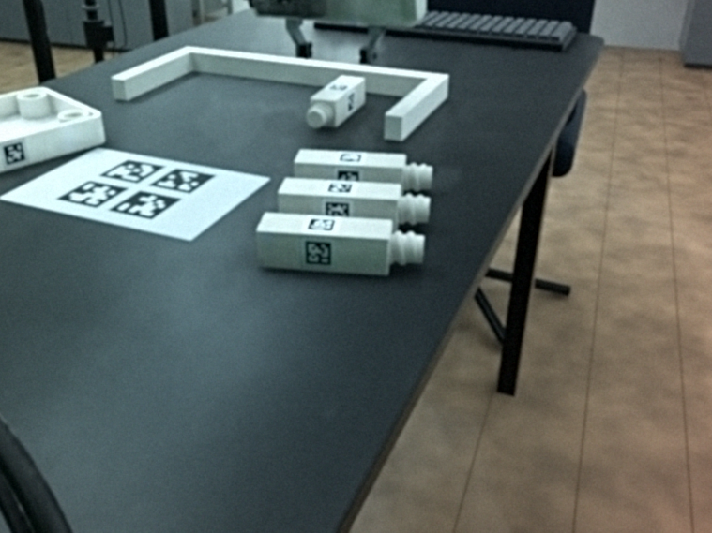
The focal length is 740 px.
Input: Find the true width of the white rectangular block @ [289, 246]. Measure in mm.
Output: About 43 mm, judging by the image.
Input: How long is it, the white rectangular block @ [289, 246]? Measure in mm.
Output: It's about 125 mm long.
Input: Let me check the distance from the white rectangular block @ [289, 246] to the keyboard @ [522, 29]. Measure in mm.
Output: Roughly 811 mm.
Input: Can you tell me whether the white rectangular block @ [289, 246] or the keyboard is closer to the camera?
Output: The white rectangular block is nearer.
